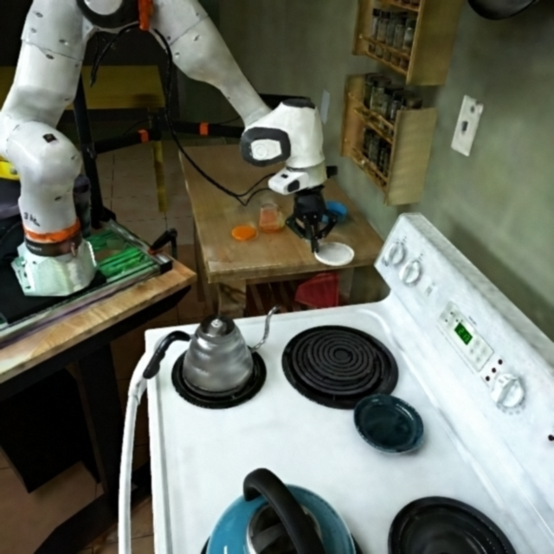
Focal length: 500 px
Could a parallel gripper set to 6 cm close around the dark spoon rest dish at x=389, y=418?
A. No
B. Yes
A
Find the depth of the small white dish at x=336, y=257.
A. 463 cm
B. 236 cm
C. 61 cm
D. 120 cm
D
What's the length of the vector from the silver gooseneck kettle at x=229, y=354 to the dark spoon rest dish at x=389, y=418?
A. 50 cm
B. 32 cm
B
